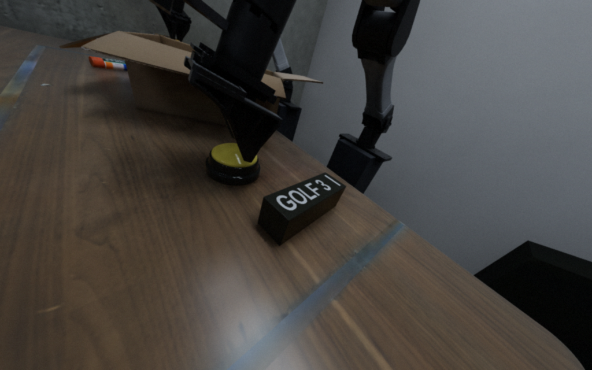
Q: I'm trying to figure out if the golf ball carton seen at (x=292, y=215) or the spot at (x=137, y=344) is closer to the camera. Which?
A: The spot at (x=137, y=344).
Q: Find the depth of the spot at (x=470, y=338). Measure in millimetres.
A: 184 mm.
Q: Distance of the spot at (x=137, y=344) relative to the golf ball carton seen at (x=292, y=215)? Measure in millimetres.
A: 144 mm.
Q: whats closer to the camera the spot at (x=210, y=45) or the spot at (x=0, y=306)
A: The spot at (x=0, y=306).
